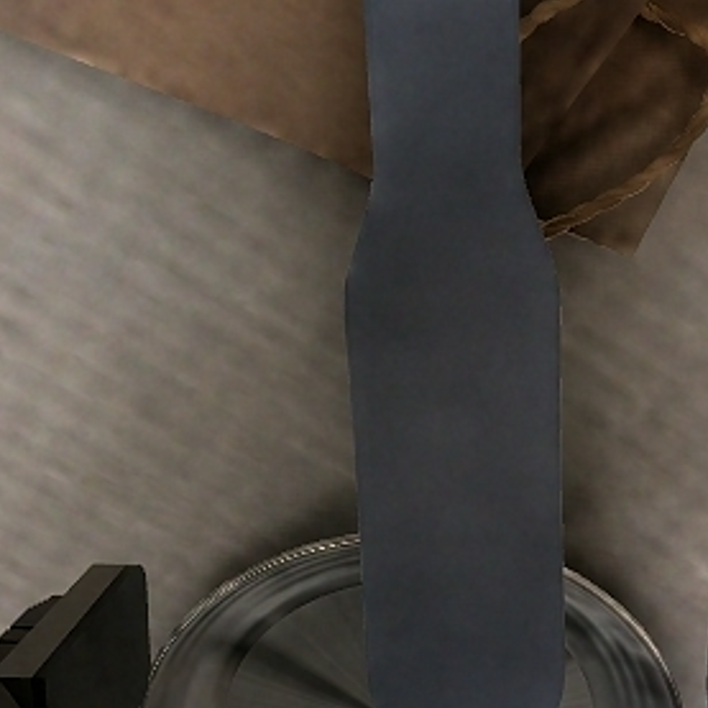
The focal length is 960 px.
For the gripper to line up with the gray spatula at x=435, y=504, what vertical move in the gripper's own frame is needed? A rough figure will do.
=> up: 1cm
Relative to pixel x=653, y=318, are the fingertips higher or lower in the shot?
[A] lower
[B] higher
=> A
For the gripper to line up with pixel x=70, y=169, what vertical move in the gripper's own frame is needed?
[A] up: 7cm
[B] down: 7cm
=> A
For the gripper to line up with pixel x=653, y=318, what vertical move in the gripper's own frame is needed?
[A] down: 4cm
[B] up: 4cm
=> B
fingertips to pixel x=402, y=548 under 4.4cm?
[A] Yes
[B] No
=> A
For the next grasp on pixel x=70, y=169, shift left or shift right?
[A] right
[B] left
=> B
